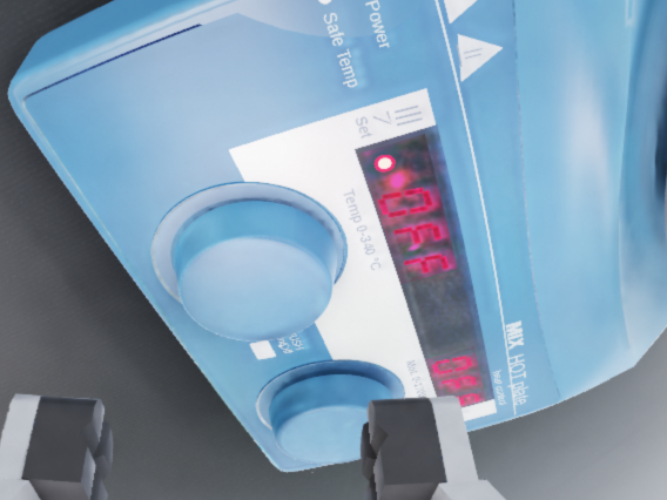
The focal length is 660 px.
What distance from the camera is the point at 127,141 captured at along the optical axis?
0.390 ft

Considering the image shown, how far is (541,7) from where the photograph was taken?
108mm

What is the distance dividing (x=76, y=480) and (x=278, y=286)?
0.195 feet

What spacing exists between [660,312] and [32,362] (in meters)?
0.200

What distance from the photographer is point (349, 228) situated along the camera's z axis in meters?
0.139

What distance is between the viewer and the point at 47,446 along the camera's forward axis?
91 millimetres

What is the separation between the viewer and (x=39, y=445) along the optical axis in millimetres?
90

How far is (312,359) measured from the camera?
170mm

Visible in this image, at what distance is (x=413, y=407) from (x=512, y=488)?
31.3 cm

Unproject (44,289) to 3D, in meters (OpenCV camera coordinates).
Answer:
(-0.080, 0.012, 0.169)

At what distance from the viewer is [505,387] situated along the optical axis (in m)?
0.189

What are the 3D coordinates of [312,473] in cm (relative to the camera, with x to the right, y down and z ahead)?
(-0.7, 9.7, 27.3)

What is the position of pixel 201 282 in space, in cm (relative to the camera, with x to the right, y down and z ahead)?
(-2.7, 0.7, 13.1)

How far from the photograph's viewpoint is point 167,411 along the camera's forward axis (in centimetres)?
21.6

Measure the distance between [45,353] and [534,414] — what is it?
0.246 metres

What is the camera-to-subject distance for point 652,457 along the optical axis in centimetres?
47.0
